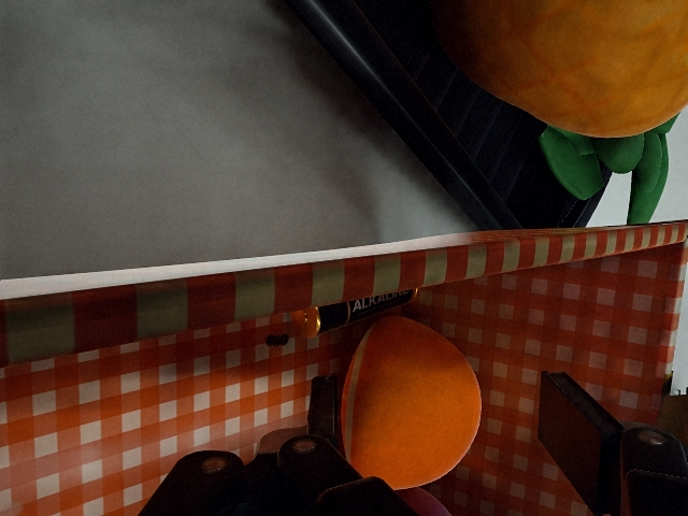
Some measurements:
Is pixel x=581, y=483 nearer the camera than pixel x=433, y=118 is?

Yes.

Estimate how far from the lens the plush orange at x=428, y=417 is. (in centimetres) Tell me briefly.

Approximately 16 cm.

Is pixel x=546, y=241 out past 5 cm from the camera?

Yes.

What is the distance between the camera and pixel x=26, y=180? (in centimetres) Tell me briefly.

13 cm from the camera.

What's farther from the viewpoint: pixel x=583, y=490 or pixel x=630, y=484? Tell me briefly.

Pixel x=583, y=490.

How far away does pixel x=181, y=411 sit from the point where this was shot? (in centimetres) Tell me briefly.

The camera is 16 cm from pixel x=181, y=411.

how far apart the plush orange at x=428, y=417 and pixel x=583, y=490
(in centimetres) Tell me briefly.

Somewhere around 4 cm.

